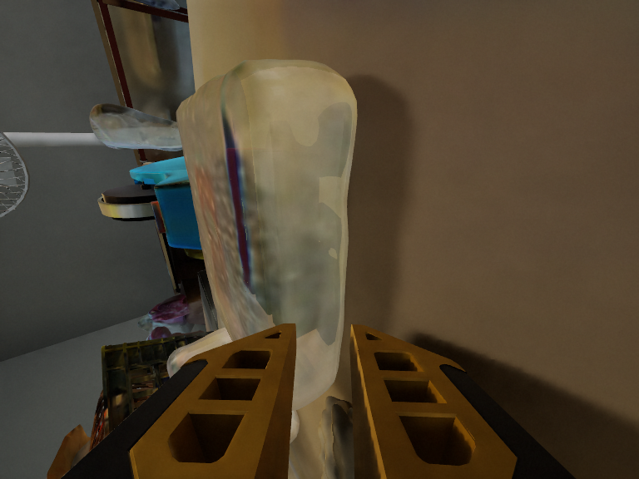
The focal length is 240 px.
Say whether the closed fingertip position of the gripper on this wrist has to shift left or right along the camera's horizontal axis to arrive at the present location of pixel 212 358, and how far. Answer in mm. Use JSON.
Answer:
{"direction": "left", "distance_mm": 30}

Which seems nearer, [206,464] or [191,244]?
[206,464]

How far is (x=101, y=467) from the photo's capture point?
34 millimetres

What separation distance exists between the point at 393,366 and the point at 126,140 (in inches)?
43.37

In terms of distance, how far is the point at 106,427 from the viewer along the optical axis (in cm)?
35.7

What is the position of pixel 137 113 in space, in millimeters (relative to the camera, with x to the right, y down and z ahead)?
(-623, -432, 821)

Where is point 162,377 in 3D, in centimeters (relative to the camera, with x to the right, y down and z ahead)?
(-27.6, 24.2, 42.1)

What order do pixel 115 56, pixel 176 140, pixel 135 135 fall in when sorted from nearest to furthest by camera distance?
pixel 135 135 < pixel 176 140 < pixel 115 56

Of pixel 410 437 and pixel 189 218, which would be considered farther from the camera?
pixel 189 218

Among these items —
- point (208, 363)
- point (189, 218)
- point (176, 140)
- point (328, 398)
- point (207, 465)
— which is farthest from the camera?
point (176, 140)

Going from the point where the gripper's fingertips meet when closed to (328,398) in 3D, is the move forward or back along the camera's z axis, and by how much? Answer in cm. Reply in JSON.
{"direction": "forward", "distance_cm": 4.3}

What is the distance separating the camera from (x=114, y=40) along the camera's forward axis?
3.240ft

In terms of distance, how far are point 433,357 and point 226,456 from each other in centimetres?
5.3

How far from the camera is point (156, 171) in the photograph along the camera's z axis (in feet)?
0.833

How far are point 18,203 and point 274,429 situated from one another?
1.168 m

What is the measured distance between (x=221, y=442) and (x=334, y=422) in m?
0.086

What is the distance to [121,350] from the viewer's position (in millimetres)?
435

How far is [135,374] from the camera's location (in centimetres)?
54.4

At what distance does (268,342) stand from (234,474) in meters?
0.039

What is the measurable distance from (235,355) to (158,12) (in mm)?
1494

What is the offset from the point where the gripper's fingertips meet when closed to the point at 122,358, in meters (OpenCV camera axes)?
(-0.354, 0.177, 0.337)

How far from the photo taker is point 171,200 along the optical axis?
200 millimetres

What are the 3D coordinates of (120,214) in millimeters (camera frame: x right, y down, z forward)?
(-193, -25, 232)

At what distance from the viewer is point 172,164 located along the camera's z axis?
284mm

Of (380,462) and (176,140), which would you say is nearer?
(380,462)

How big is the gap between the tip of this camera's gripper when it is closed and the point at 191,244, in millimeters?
174

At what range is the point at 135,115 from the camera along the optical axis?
2.664ft
